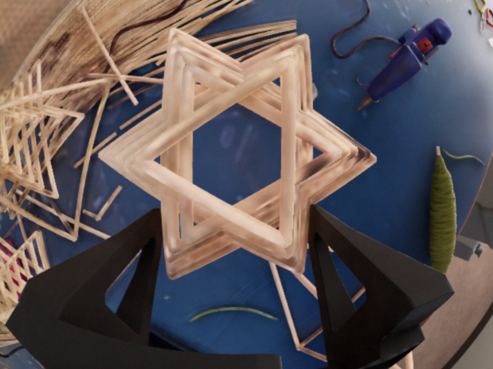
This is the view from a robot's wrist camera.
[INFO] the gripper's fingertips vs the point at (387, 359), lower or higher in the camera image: Higher.
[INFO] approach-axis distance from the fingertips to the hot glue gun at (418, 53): 8 centimetres.
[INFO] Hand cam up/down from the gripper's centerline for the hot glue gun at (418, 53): Up.
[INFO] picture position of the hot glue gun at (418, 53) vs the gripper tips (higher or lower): Higher.
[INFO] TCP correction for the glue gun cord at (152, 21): Left: 8 centimetres; up: 11 centimetres.
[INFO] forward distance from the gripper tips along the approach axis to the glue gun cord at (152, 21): 14 centimetres.
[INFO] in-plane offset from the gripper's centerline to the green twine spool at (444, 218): Right: 23 centimetres; down: 7 centimetres.
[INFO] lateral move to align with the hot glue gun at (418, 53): Right: 16 centimetres.
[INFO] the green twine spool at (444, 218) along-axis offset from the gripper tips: 4 centimetres.
